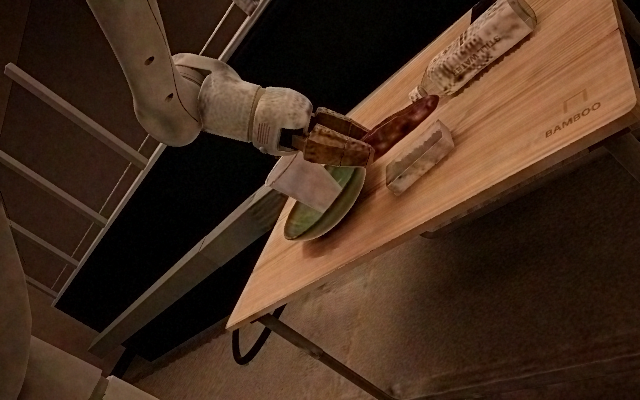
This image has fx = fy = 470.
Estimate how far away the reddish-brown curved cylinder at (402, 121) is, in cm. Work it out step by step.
True size ≈ 10.5 cm
Edge pixels: (372, 146), (434, 95)
Size in the image = √((434 − 372)² + (146 − 95)²) = 80 px
Distance = focal length × true size / size in the image = 470 × 10.5 / 80 = 61.7 cm
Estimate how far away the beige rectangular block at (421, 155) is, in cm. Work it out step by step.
True size ≈ 11.8 cm
Edge pixels: (387, 187), (449, 130)
Size in the image = √((449 − 387)² + (187 − 130)²) = 84 px
Distance = focal length × true size / size in the image = 470 × 11.8 / 84 = 66.0 cm
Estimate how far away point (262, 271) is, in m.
0.991
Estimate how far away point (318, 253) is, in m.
0.792
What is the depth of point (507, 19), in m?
0.645
